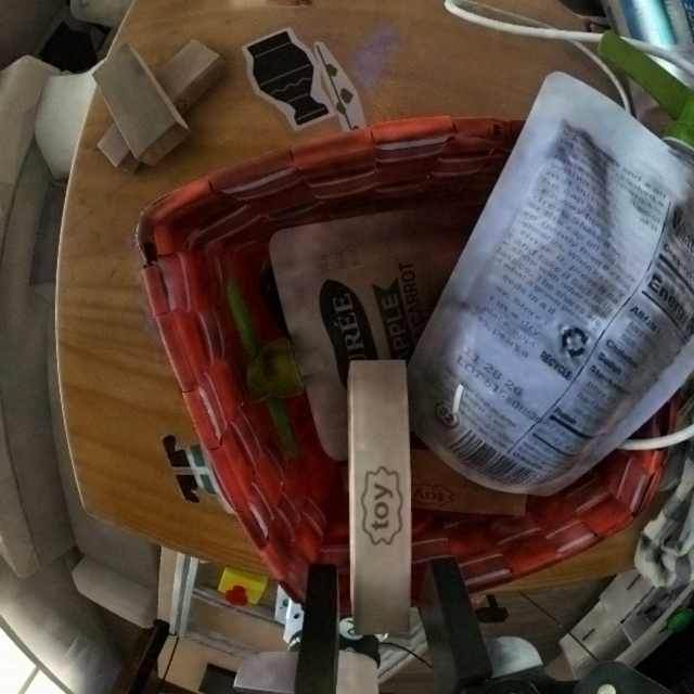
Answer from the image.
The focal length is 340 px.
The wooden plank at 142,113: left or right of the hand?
left
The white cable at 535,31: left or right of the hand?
right
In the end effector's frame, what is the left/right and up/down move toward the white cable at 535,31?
right 5.2 cm / up 16.6 cm
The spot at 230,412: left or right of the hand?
left
